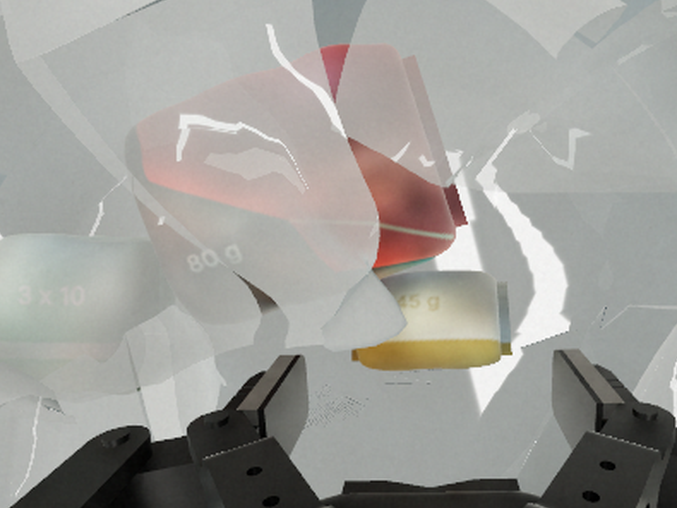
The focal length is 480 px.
[INFO] excess range of pixel x=419, y=208 relative to pixel x=287, y=412: 2.0 cm
[INFO] pixel x=617, y=491 camera depth: 6.4 cm
[INFO] measured depth of pixel x=425, y=273: 16.7 cm
[INFO] pixel x=81, y=465 depth value: 9.8 cm
[INFO] pixel x=295, y=481 range from camera: 7.7 cm
